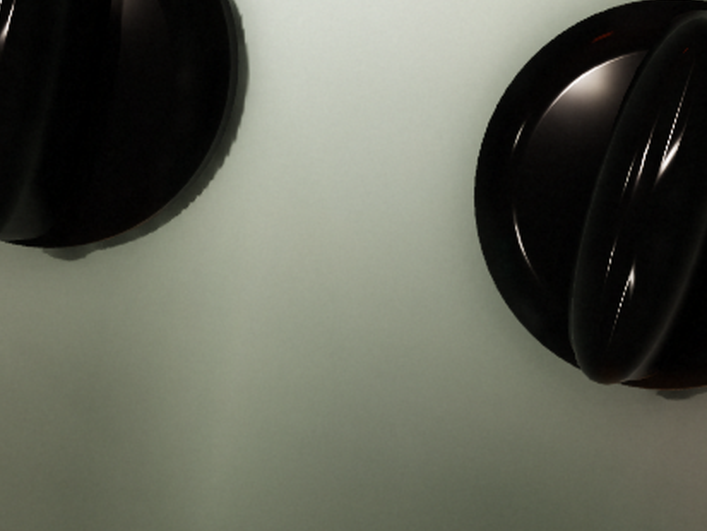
* **the stove knob near x=706, y=124 camera range:** 39.0 centimeters
* **estimated depth of the spot at pixel x=93, y=7:** 41.5 centimeters
* **the spot at pixel x=702, y=141 distance to camera:** 39.0 centimeters
* **the spot at pixel x=146, y=411 distance from viewpoint:** 43.2 centimeters
* **measured depth of the spot at pixel x=623, y=475:** 42.2 centimeters
* **the spot at pixel x=64, y=120 depth value:** 41.4 centimeters
